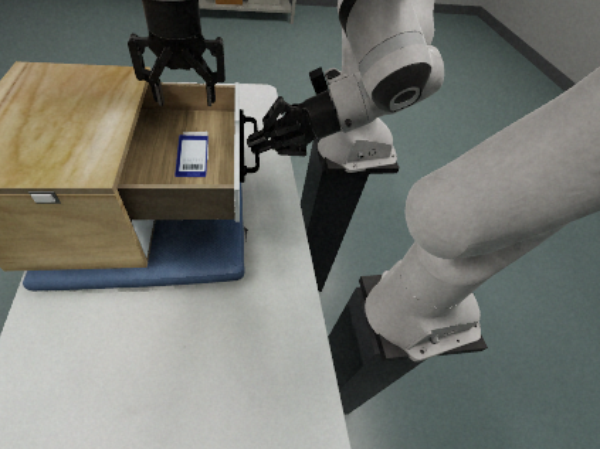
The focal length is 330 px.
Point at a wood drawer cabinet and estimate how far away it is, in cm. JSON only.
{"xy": [105, 167], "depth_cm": 49.5}
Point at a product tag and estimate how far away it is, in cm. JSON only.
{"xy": [189, 155], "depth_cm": 63.4}
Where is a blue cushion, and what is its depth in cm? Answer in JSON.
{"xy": [189, 254], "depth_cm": 66.5}
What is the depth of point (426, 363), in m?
1.36
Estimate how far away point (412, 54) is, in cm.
44.9
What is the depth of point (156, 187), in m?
0.51
